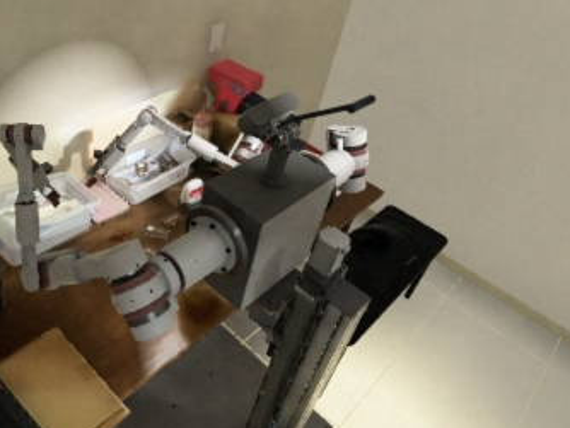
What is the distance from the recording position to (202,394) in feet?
5.819

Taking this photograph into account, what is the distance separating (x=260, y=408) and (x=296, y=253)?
0.479 metres

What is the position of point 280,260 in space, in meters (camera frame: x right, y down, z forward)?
(-0.012, 0.106, 1.165)

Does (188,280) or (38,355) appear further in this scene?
(38,355)

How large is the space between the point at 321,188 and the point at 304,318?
0.287 m

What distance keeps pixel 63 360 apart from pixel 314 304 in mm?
719

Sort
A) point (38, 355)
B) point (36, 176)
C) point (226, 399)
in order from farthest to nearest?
point (226, 399)
point (38, 355)
point (36, 176)

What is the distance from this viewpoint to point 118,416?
124.7cm

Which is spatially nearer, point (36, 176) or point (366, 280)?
point (36, 176)

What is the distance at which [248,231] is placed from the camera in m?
1.004

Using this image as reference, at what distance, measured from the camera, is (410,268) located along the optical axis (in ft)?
7.960

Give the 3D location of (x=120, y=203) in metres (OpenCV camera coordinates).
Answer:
(-0.638, -0.038, 1.851)

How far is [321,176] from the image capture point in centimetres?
113.8

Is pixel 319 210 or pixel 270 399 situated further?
pixel 270 399

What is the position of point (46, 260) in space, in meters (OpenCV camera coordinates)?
(-0.573, 0.114, 1.128)

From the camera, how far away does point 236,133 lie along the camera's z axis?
205.3 cm

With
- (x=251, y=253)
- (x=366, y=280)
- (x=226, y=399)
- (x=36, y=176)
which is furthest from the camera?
(x=366, y=280)

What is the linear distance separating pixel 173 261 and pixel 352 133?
64.5 cm

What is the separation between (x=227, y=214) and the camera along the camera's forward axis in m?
1.021

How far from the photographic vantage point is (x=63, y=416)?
1.189m

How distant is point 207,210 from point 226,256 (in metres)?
0.101

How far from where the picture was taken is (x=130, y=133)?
5.030ft

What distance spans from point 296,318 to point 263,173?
331 millimetres
